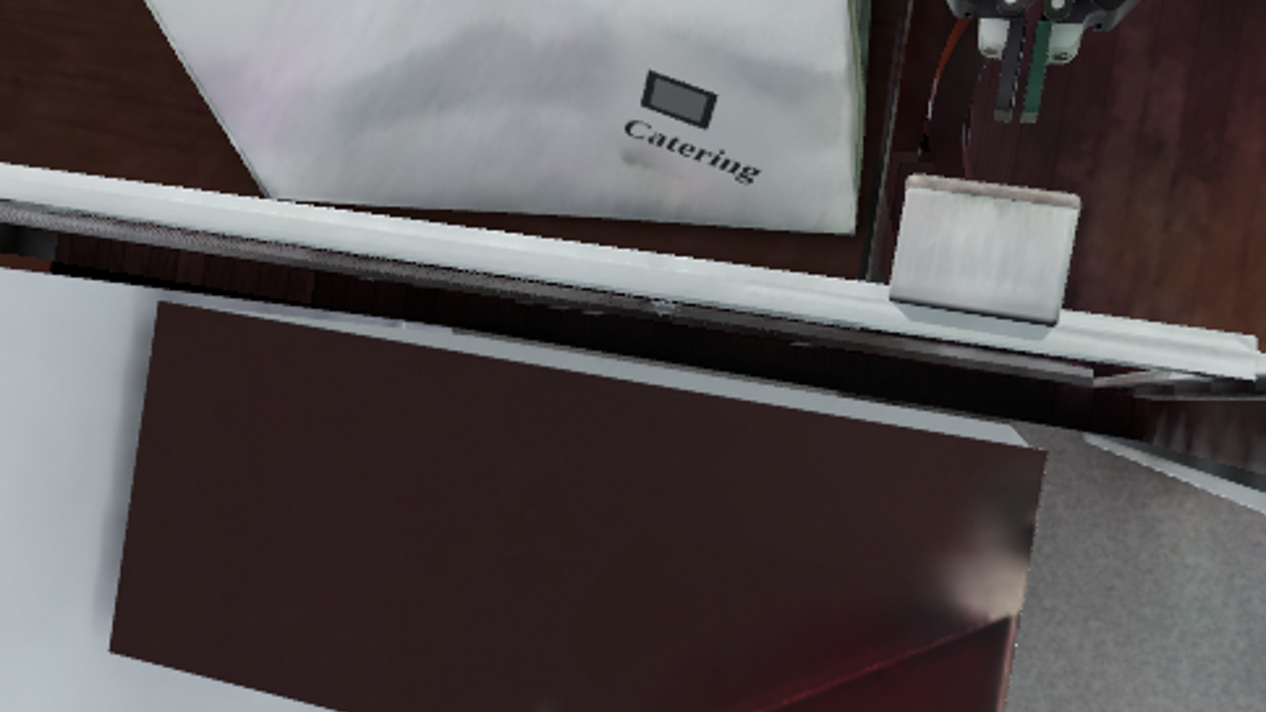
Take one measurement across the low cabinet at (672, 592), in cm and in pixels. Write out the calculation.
Real span ≈ 91.3 cm
Endpoints: (130, 499), (1014, 652)
Span in the image = √((1014 - 130)² + (652 - 499)²) = 897 px
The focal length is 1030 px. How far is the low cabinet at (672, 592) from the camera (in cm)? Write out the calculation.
Distance from the camera = focal length · real span / span in the image = 1030 · 91.3 / 897 = 104.8 cm
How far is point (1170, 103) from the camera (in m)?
1.520
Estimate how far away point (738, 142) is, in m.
0.802
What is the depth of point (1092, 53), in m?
1.542
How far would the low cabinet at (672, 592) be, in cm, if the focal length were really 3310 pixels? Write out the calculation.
Distance from the camera = focal length · real span / span in the image = 3310 · 91.3 / 897 = 336.9 cm
